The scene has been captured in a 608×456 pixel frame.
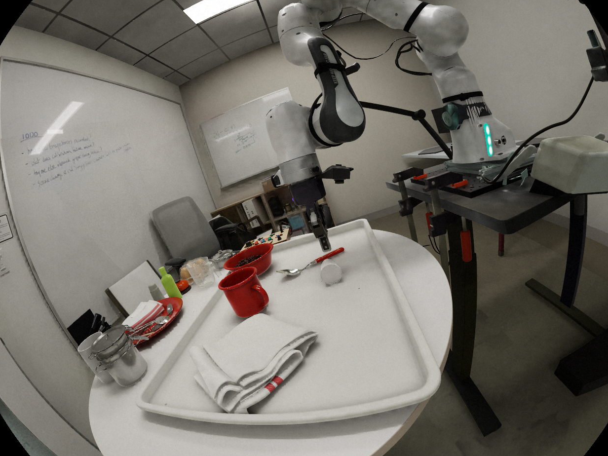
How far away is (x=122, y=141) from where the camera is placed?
1.55 metres

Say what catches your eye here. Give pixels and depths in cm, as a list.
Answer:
- red cup [246,304]: 47.7 cm
- white folded towel [248,354]: 33.2 cm
- white angular box [578,161]: 18.7 cm
- white seasoning bottle [333,274]: 50.5 cm

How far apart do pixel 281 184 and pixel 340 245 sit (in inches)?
10.33

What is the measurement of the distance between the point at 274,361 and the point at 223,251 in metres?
0.68

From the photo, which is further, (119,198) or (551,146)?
(119,198)

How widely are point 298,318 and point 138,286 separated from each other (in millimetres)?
1419

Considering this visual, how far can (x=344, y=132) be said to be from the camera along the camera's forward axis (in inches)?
17.44

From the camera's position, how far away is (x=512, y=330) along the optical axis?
0.83m

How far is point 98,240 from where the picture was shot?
3.831ft

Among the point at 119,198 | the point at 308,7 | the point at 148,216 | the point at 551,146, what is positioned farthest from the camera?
the point at 148,216

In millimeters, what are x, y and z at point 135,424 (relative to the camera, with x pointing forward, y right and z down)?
(243, -275, 318)

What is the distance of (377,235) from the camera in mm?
691

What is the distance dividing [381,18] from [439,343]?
71.0cm

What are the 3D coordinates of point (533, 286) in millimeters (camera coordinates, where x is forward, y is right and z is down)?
(912, 1266, 321)

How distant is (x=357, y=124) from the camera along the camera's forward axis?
1.441 feet

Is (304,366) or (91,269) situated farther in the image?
(91,269)

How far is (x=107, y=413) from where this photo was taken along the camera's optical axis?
0.26m

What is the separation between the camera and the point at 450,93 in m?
0.45
